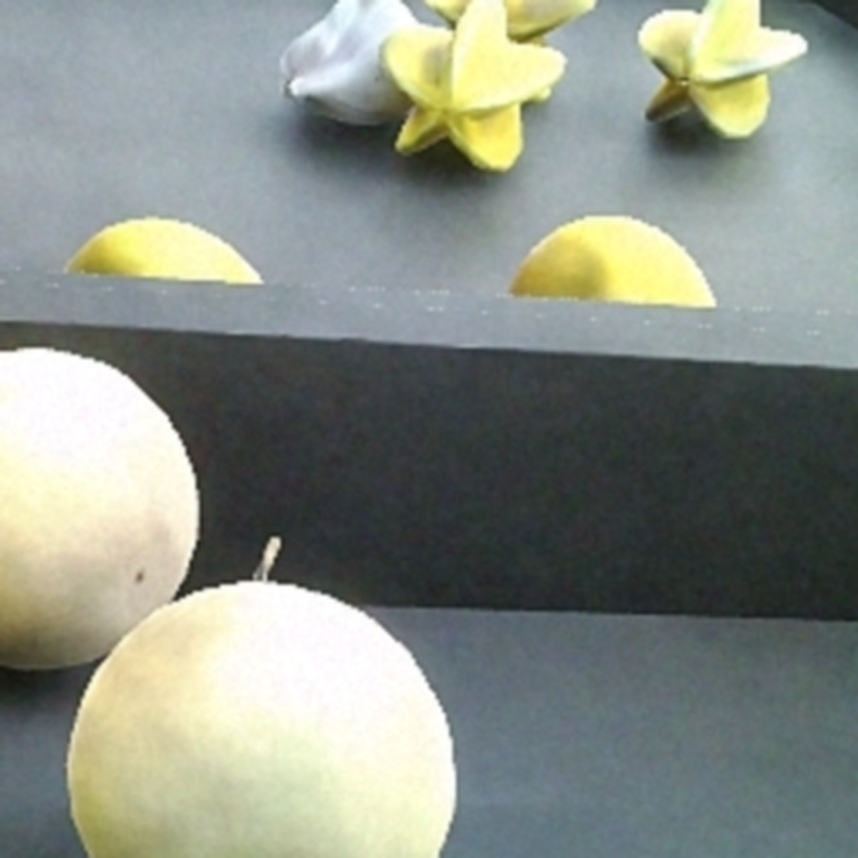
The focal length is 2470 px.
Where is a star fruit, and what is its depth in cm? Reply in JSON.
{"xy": [461, 72], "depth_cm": 97.2}
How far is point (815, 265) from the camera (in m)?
0.960
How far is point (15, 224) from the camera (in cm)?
88.3
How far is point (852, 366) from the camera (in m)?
0.641
